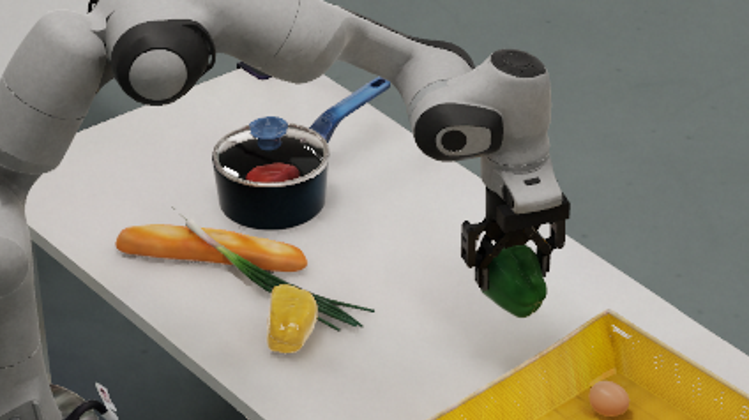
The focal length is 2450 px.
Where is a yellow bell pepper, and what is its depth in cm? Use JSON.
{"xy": [299, 320], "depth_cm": 335.6}
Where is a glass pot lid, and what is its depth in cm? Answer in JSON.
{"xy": [248, 159], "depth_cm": 358.9}
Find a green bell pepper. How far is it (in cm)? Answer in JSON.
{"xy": [525, 297], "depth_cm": 321.0}
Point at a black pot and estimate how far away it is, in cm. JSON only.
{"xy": [244, 198], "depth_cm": 357.9}
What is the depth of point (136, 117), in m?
3.863
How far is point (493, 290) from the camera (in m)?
3.231
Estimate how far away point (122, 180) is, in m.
3.719
